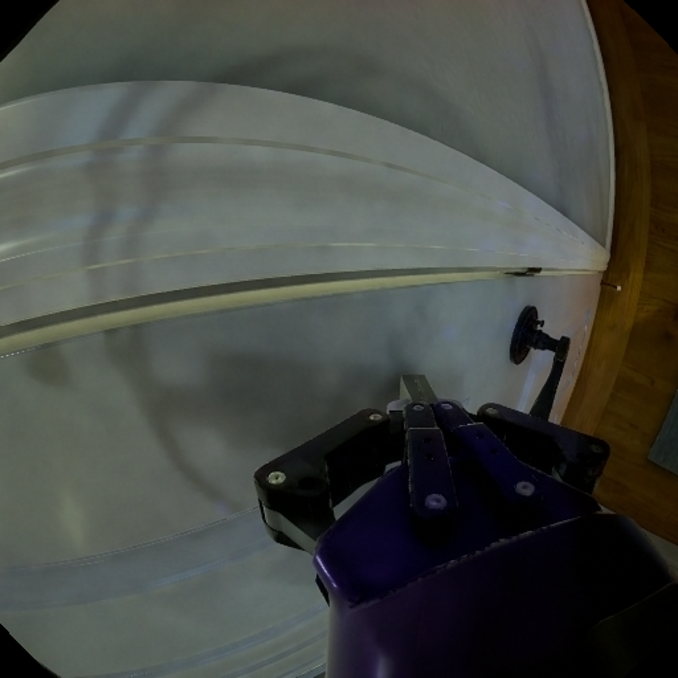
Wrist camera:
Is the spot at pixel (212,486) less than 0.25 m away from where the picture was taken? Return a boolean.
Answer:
true
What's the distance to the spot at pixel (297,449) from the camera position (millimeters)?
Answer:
Maybe 94 mm.
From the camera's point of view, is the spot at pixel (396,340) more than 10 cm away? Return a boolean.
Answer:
true
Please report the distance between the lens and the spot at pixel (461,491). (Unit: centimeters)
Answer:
The depth is 7.3 cm.
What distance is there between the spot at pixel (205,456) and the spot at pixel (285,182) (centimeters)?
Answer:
My estimate is 10.7 cm.
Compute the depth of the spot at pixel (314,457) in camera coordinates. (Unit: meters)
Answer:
Maybe 0.090 m.
